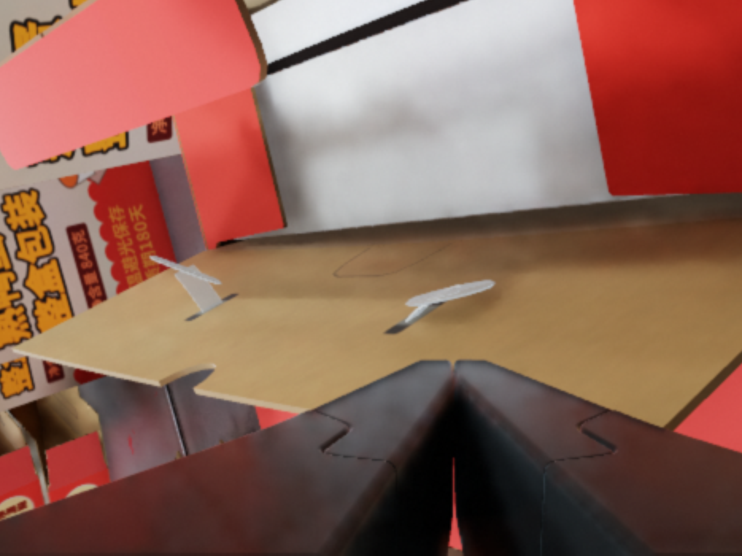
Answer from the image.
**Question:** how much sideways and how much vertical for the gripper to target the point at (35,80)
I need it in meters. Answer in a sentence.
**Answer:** Centering the claw on the point at (35,80) means moving it 0.099 metres to the left and 0.016 metres up.

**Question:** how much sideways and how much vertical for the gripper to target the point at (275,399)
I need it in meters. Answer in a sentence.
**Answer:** Centering the claw on the point at (275,399) means moving it 0.034 metres to the left and 0.037 metres down.

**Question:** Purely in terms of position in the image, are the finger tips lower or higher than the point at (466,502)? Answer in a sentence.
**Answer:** In the image, the finger tips appear higher than the point at (466,502).

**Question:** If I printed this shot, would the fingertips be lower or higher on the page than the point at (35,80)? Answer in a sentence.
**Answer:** The fingertips are lower in the shot.

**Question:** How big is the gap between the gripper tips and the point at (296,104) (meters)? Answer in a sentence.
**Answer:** The point at (296,104) lies roughly 0.219 metres from the fingertips.

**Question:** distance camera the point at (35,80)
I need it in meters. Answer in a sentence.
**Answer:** The distance between the lens and the point at (35,80) is 0.224 metres.

